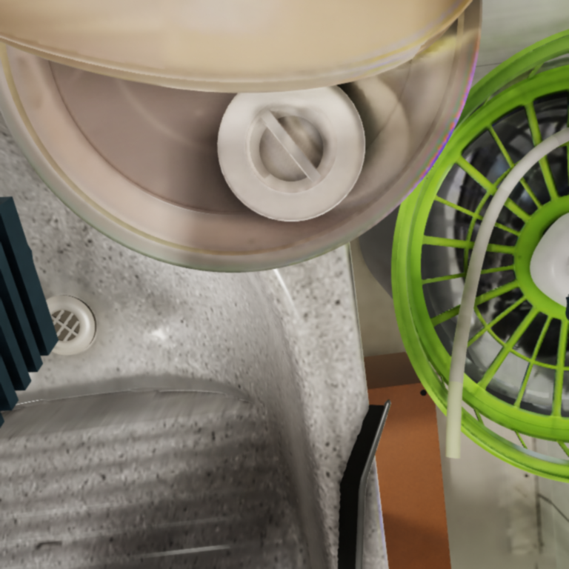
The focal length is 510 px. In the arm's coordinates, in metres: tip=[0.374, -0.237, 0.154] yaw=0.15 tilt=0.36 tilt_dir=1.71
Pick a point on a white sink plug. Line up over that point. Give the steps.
White sink plug: at (289, 175)
Going straight down, the gripper lands at: (296, 235)
Error right in the picture ≈ -0.002 m
Error up in the picture ≈ 0.015 m
Picture right, in the arm's axes = (cos(yaw), sin(yaw)) = (cos(0.15), sin(0.15)) = (0.989, 0.149)
Picture up, in the arm's axes = (-sin(yaw), cos(yaw)) = (-0.149, 0.989)
Move = error right × picture right + error up × picture up = -0.002 × (0.989, 0.149) + 0.015 × (-0.149, 0.989) = (-0.004, 0.015) m
New position = tip + move = (0.374, -0.237) + (-0.004, 0.015) = (0.370, -0.222) m
Length of the move = √((-0.004)² + 0.015²) = 0.016 m
Lined up before the move (within 0.02 m)? 0.016 < 0.02, so yes
